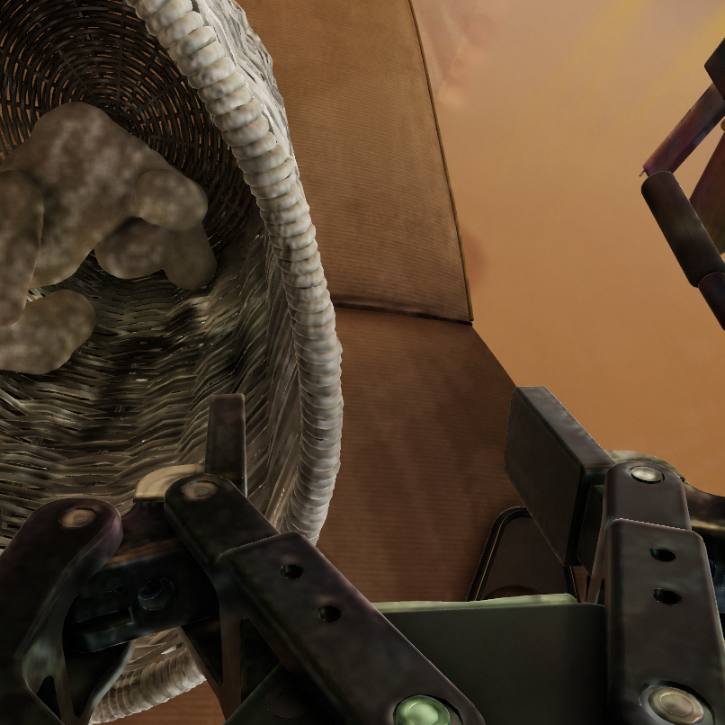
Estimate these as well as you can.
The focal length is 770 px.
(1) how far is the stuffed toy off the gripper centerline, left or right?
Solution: left by 12.1 centimeters
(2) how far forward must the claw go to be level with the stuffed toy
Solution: 19.1 centimeters
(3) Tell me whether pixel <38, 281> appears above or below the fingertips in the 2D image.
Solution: above
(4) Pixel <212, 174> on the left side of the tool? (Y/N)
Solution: Y
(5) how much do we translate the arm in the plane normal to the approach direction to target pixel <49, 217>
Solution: left by 12.0 centimeters, then up by 0.5 centimeters
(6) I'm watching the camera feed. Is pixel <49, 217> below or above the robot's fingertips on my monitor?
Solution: above
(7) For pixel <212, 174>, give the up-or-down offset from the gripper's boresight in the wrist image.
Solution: up by 1.5 centimeters
